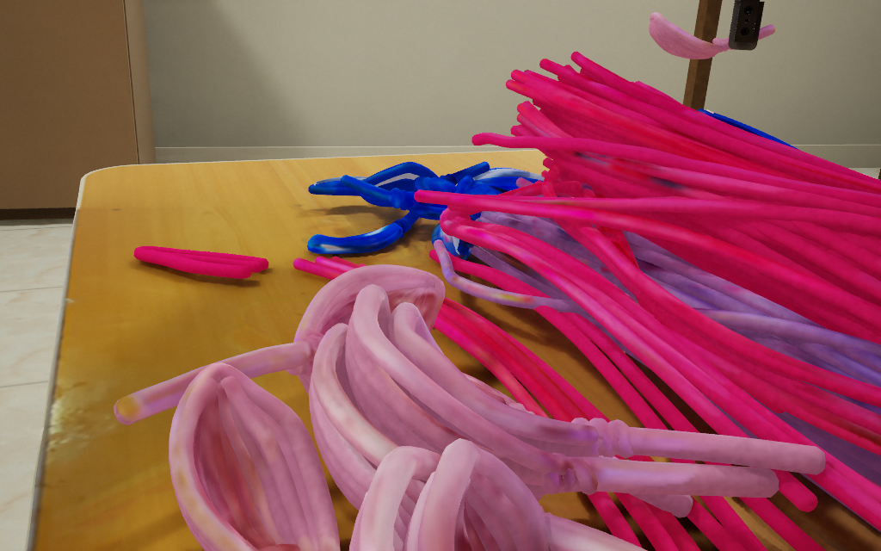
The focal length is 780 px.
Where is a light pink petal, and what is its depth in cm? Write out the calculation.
Pixel: (675, 43)
Edge pixels: (648, 27), (718, 53)
Size in the image = √((718 - 648)² + (53 - 27)²) = 75 px
Real size ≈ 6.1 cm
Distance from the camera = focal length × real size / size in the image = 780 × 6.1 / 75 = 63.4 cm
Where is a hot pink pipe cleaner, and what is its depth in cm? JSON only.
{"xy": [503, 377], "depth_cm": 30.2}
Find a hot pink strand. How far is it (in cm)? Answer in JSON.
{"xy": [626, 318], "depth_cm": 27.6}
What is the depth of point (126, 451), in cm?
25.3
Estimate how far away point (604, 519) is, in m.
0.229
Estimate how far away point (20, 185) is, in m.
1.835
